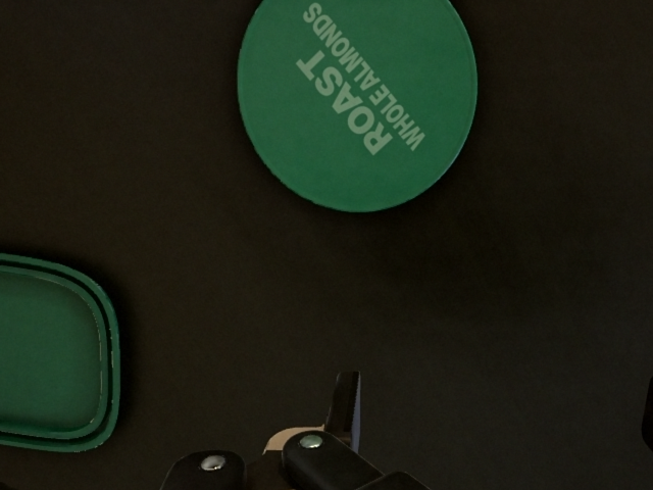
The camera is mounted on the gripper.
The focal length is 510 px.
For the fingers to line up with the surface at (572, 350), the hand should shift 1.8 inches right.
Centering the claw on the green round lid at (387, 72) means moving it 1.4 inches left and 3.8 inches up.
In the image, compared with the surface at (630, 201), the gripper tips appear lower.
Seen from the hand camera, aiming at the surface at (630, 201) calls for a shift up.
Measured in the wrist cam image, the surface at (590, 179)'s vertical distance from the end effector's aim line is 2.4 inches up.
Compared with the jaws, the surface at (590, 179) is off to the right.
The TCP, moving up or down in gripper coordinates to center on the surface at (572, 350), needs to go 0.5 inches down.
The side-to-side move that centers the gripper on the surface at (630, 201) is 2.4 inches right.
